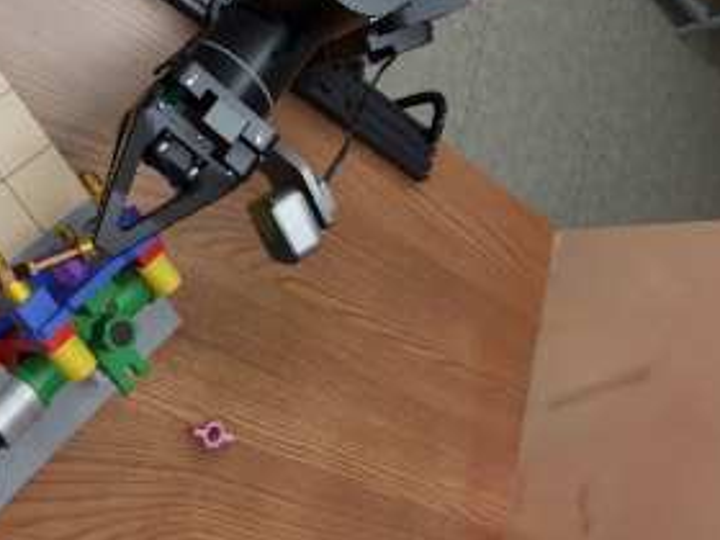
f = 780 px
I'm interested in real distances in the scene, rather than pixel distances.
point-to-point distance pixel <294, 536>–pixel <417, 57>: 158.6 cm
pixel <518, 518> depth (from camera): 104.1 cm
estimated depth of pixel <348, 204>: 88.1 cm
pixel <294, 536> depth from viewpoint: 80.2 cm
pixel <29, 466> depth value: 57.8 cm
